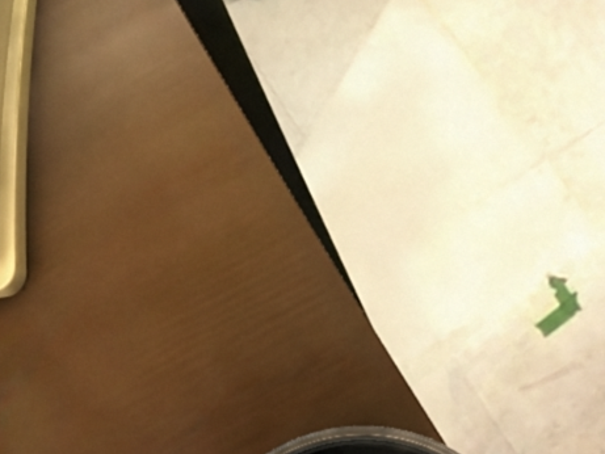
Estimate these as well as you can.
What distance separates pixel (553, 16) from pixel (543, 158), in cm? Digits only. Answer: 27.9
I'd like to know the distance between pixel (505, 272) and pixel (324, 330). I need it in cm. Digits only. Answer: 77.0
Checking: how far is pixel (324, 330) from my camera right now, in cm? Digits only. Answer: 18.9
quick q: pixel (543, 158) under 200 cm from the cam? Answer: Yes
